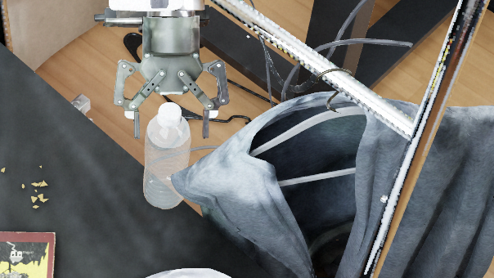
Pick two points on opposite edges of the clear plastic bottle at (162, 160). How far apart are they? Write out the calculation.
Real size: about 5.9 cm
Opposite edges: (144, 160), (188, 162)
Size in the image = sqrt((188 - 144)^2 + (162 - 160)^2) = 44 px
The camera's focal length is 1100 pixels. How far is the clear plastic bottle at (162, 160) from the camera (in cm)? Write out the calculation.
Distance from the camera = focal length * real size / size in the image = 1100 * 5.9 / 44 = 147.5 cm
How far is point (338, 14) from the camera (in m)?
1.883
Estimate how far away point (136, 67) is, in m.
1.448
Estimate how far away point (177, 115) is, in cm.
141.2
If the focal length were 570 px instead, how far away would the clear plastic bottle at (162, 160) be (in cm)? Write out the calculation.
Distance from the camera = focal length * real size / size in the image = 570 * 5.9 / 44 = 76.4 cm
